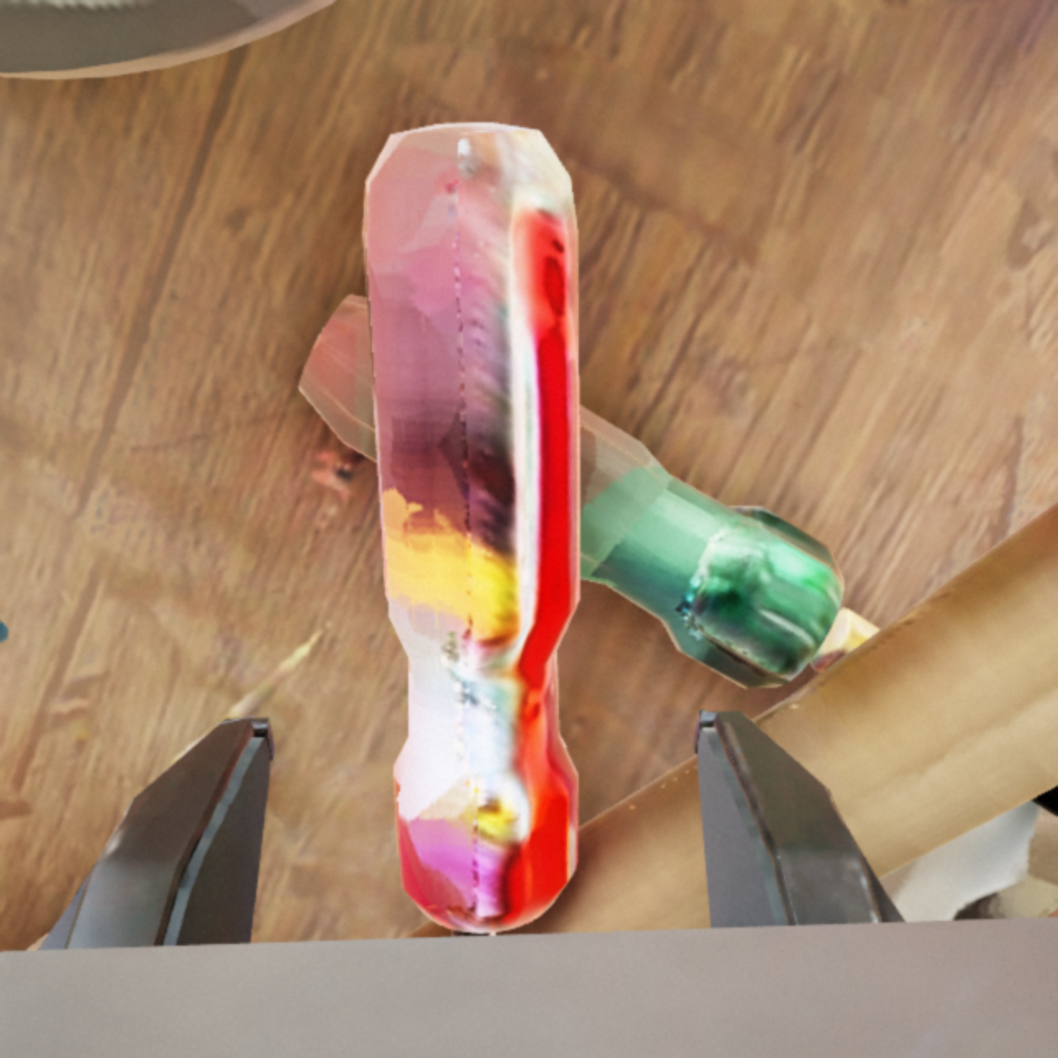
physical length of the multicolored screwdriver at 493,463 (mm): 99
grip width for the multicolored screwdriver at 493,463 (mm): 24
